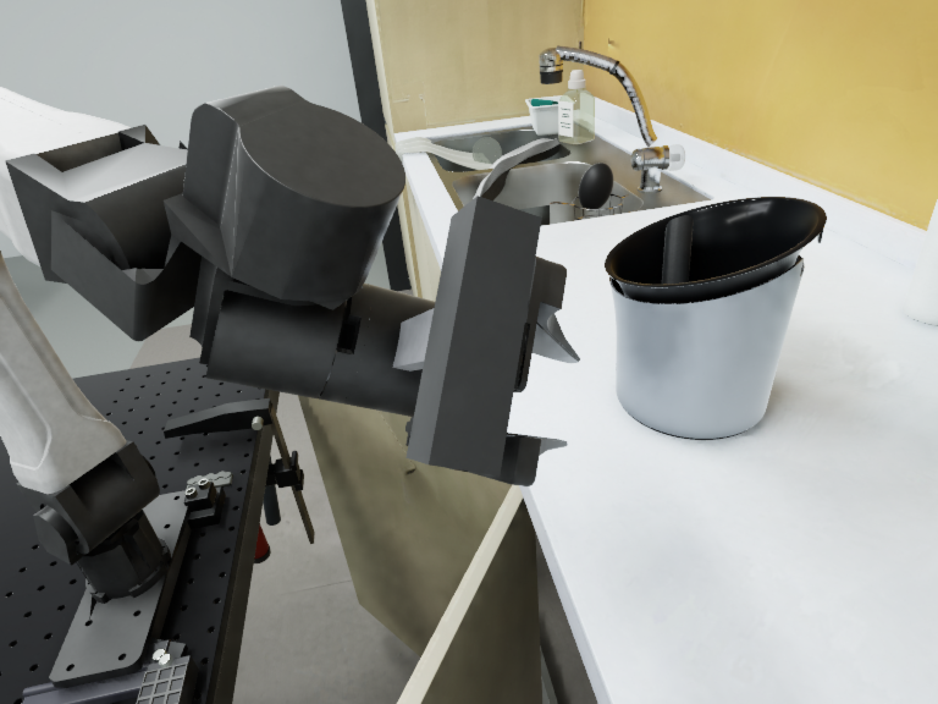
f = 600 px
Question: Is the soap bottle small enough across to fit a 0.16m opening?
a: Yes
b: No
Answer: a

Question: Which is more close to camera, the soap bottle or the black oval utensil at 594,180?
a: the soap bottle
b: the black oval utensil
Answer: b

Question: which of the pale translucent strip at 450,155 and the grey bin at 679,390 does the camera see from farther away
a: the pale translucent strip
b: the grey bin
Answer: a

